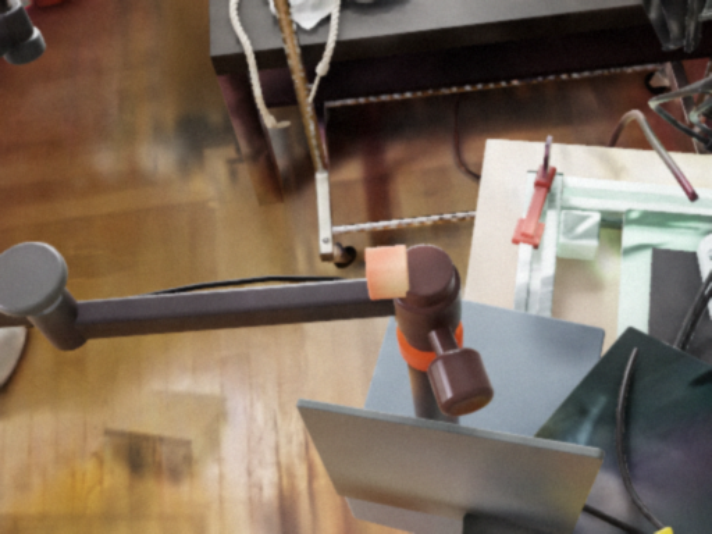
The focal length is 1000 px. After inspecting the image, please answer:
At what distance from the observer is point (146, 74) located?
2196mm

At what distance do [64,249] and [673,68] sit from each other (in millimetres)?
1240

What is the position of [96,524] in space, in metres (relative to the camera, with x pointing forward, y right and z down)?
(1.725, -0.447, 0.445)

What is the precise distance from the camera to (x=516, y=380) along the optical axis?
0.88m

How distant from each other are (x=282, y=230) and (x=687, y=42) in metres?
0.84

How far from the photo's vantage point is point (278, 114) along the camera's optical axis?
2.11 meters

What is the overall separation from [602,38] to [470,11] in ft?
1.18

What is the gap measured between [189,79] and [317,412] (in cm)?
164.7

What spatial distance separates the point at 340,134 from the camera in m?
2.07

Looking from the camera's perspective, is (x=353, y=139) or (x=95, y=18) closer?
(x=353, y=139)

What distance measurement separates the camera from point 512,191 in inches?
42.74

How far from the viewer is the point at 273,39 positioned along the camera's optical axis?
1.61 m

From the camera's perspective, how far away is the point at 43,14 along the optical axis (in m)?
2.31

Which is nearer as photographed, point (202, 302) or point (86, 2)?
point (202, 302)

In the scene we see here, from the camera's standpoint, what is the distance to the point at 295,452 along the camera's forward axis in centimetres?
175.0

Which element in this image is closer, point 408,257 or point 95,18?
point 408,257

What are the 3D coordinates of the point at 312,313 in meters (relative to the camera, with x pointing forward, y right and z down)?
(0.572, -0.025, 0.027)

